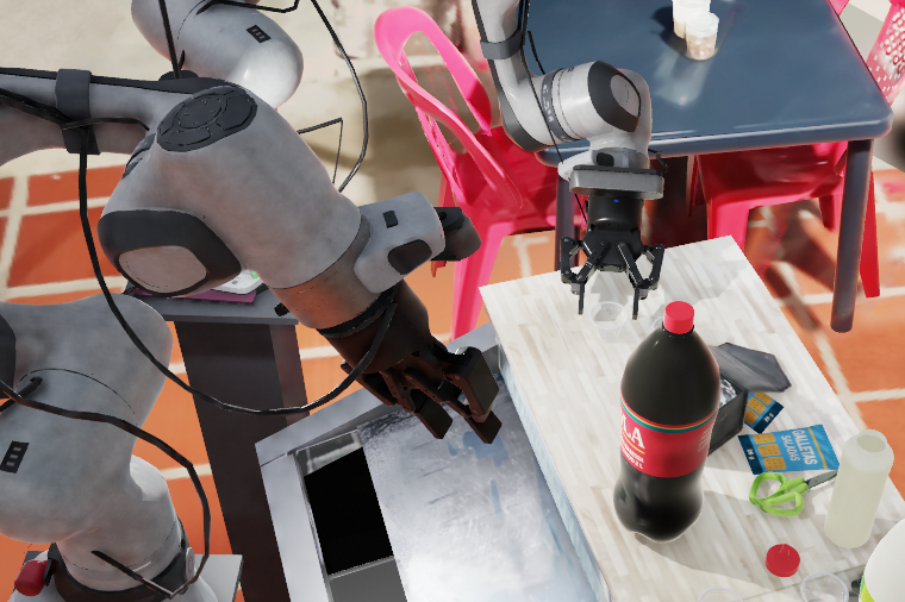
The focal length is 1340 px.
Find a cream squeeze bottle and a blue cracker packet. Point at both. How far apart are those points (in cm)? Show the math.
Cream squeeze bottle: pixel (872, 456), depth ≈ 146.0 cm
Blue cracker packet: pixel (810, 453), depth ≈ 165.2 cm
Difference across the image ≈ 4.0 cm
Depth difference = 165.2 − 146.0 = 19.2 cm
Total distance = √(difference across the image² + depth difference²) = √(4.0² + 19.2²) = 19.6 cm
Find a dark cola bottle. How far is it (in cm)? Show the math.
Location: (654, 434)
Edges: (620, 428), (710, 436)
Size in pixels = √((710 − 620)² + (436 − 428)²) = 90 px
Actual size ≈ 9.7 cm
Distance = focal length × actual size / size in pixels = 1340 × 9.7 / 90 = 144.4 cm
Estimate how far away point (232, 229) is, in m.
0.923
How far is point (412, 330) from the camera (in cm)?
102.4
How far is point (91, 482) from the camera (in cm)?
111.8
